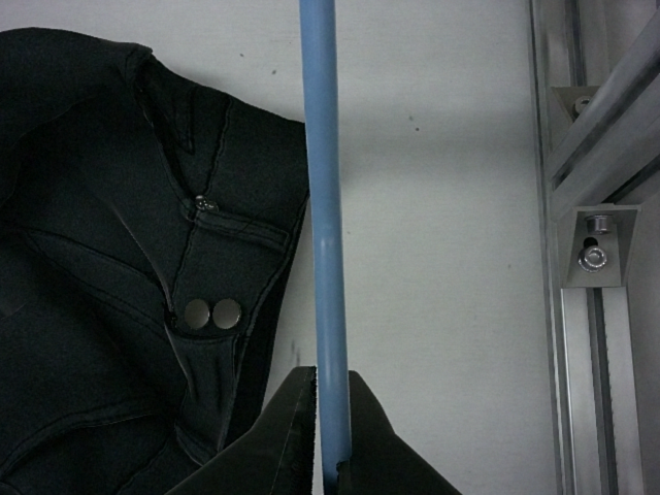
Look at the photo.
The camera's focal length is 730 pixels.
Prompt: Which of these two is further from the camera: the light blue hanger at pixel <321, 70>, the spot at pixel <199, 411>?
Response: Between the light blue hanger at pixel <321, 70> and the spot at pixel <199, 411>, the greater distance from the camera belongs to the spot at pixel <199, 411>.

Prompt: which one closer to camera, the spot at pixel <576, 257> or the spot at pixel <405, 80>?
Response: Of the spot at pixel <576, 257> and the spot at pixel <405, 80>, the lower depth value goes to the spot at pixel <576, 257>.

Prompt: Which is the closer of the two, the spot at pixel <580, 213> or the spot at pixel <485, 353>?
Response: Of the spot at pixel <580, 213> and the spot at pixel <485, 353>, the shallower in depth is the spot at pixel <580, 213>.

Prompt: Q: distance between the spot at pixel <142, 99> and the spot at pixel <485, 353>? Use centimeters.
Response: Between the spot at pixel <142, 99> and the spot at pixel <485, 353>, the distance is 25.7 cm.

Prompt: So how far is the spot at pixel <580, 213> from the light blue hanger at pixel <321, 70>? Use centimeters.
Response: The distance from the spot at pixel <580, 213> to the light blue hanger at pixel <321, 70> is 34.0 cm.

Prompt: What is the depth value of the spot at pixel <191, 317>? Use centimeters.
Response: The camera sees the spot at pixel <191, 317> at a depth of 42.2 cm.

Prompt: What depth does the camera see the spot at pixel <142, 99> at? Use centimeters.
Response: The camera sees the spot at pixel <142, 99> at a depth of 42.3 cm.

